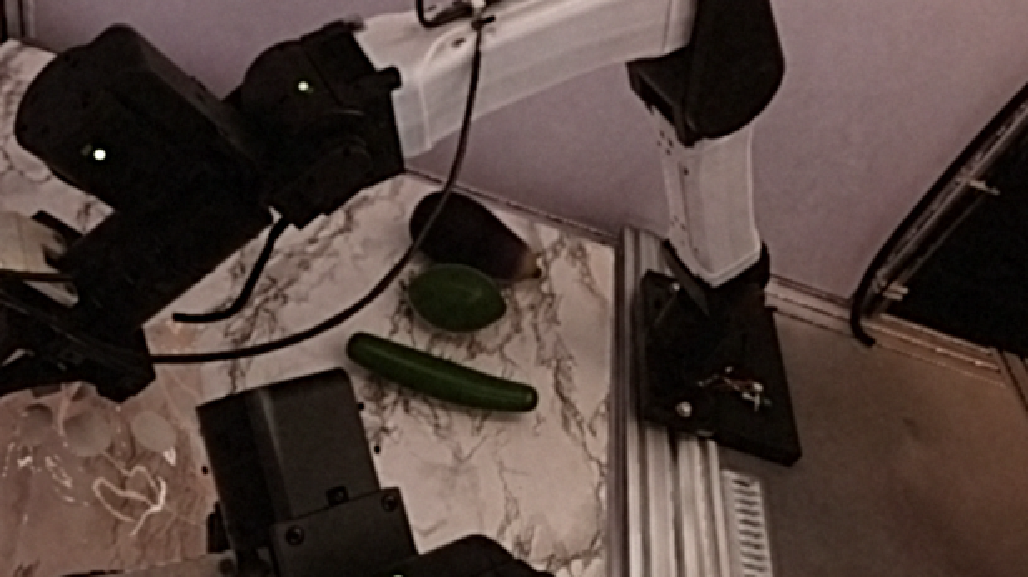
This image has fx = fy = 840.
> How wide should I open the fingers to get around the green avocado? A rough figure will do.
7 cm
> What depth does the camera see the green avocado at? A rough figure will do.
74 cm
